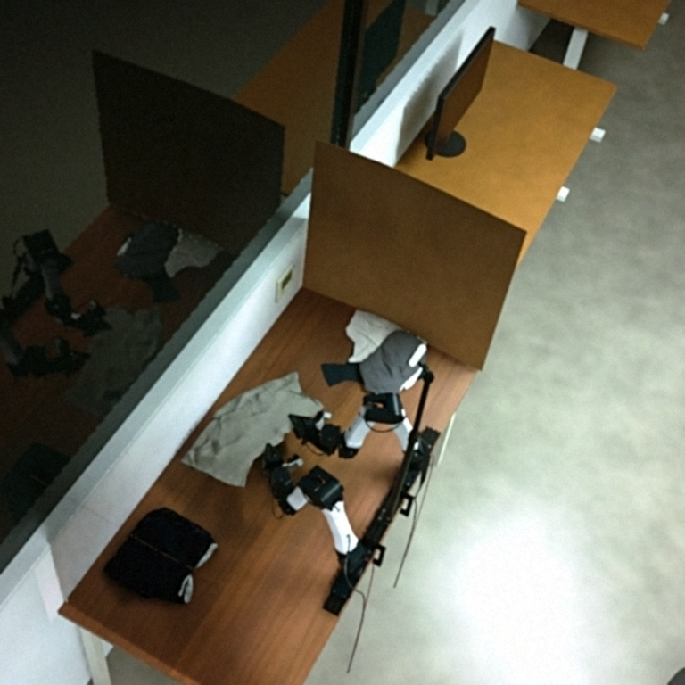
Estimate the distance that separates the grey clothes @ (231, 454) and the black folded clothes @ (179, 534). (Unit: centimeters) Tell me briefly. Approximately 33 cm.
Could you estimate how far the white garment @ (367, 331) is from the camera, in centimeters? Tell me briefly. Estimated at 420 cm.
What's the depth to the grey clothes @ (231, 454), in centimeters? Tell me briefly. Depth: 364 cm.
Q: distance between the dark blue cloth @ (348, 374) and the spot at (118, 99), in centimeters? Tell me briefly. approx 180 cm
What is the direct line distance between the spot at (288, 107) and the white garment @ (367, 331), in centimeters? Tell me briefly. Approximately 103 cm.
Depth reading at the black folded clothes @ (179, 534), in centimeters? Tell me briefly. 351 cm, roughly.
